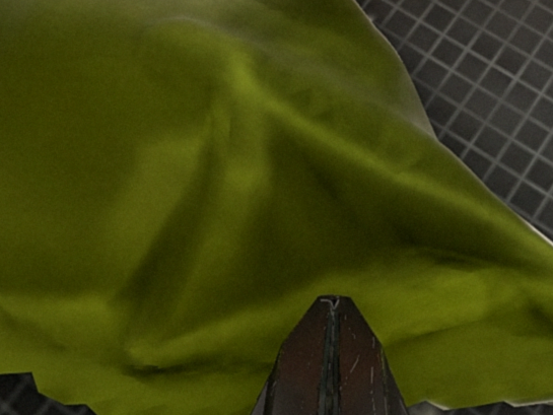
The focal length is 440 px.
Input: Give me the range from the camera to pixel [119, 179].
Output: Measured from the camera, pixel [119, 179] is 4.9 in away.
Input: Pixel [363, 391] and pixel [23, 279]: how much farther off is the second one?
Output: Pixel [23, 279] sits deeper in the scene than pixel [363, 391], by 2.2 in.
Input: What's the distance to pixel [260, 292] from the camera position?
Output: Looking through the camera, pixel [260, 292] is about 4.3 in away.
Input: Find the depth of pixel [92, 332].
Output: The camera sees pixel [92, 332] at a depth of 4.7 in.
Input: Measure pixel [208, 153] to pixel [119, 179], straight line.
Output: Measured in 3D, the distance from pixel [208, 153] to pixel [119, 179] is 0.9 in.
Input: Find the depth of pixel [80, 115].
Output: In camera coordinates, pixel [80, 115] has a depth of 5.0 in.
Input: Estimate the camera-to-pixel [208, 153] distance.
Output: The distance between the lens and pixel [208, 153] is 4.8 in.
